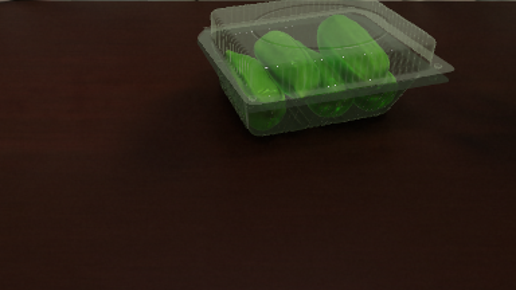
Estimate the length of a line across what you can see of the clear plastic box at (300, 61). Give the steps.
Actual span ~ 21.6 cm
Edges: (218, 76), (434, 38)
Span in the image = sqrt((434 - 218)**2 + (76 - 38)**2) = 219 px
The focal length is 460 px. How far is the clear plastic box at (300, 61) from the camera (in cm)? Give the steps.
Depth = focal length * actual span / span in the image = 460 * 21.6 / 219 = 45.4 cm
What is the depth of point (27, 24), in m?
0.686
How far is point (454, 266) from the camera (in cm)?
37.7
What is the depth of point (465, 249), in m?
0.390
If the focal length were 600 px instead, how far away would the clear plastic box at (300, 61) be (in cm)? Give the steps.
Depth = focal length * actual span / span in the image = 600 * 21.6 / 219 = 59.2 cm
